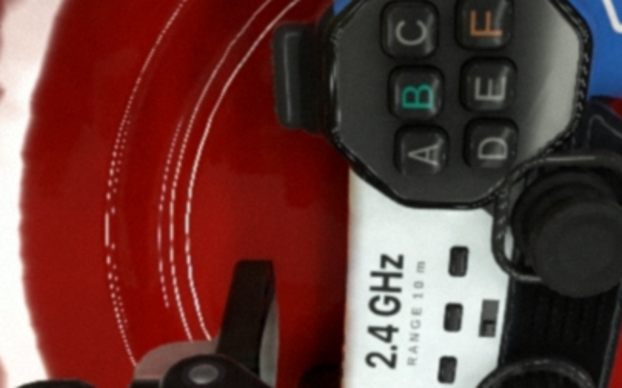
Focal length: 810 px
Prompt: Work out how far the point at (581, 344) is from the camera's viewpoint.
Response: 164 millimeters

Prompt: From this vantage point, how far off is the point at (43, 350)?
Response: 189 millimeters

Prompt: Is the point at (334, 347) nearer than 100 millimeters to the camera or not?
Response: No

